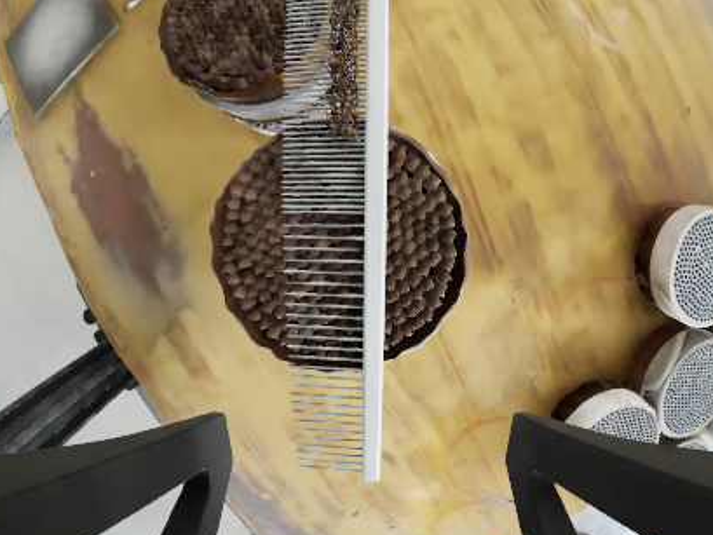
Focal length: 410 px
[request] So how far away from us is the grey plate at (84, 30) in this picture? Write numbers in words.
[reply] Twenty-three centimetres.
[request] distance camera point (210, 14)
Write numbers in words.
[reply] Fifteen centimetres.
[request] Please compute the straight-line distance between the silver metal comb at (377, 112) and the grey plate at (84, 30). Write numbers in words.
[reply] Twenty-nine centimetres.
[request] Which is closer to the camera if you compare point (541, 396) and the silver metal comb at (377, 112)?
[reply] The silver metal comb at (377, 112).
